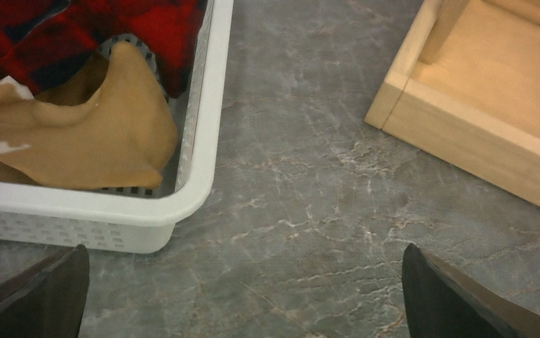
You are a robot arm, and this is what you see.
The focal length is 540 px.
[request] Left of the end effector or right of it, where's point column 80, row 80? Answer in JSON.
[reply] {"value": "left"}
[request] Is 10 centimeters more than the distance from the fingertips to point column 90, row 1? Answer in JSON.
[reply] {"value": false}
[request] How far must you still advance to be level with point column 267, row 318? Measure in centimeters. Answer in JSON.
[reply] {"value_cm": 8.4}
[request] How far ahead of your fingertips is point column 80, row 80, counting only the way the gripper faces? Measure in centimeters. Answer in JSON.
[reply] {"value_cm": 22.6}
